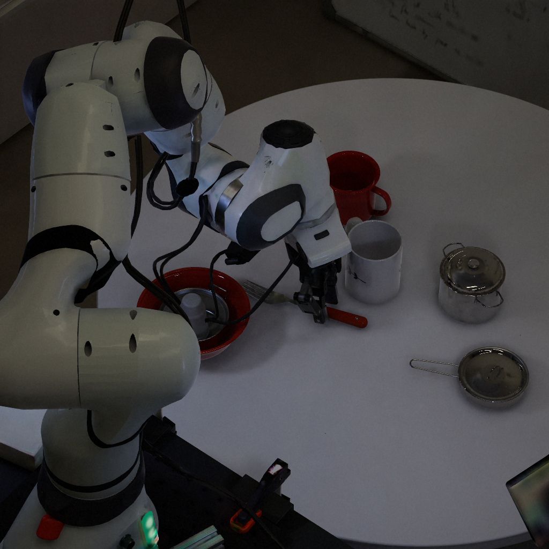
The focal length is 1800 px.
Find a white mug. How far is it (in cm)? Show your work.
Pixel: (382, 282)
Edge pixels: (373, 304), (374, 219)
Apparent size = sqrt((374 - 373)^2 + (304 - 219)^2) = 85 px
Actual size: about 12.5 cm
Distance = focal length * actual size / apparent size = 1800 * 12.5 / 85 = 264.7 cm
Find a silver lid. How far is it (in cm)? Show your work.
Pixel: (470, 279)
Edge pixels: (439, 271), (505, 271)
Apparent size = 505 - 439 = 66 px
Actual size: about 9.6 cm
Distance = focal length * actual size / apparent size = 1800 * 9.6 / 66 = 261.8 cm
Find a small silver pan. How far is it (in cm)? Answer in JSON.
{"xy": [489, 405], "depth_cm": 252.2}
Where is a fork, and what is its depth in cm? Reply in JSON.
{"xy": [338, 316], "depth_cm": 263.1}
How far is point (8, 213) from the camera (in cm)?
379.6
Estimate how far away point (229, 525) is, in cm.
225.8
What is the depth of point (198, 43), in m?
4.15
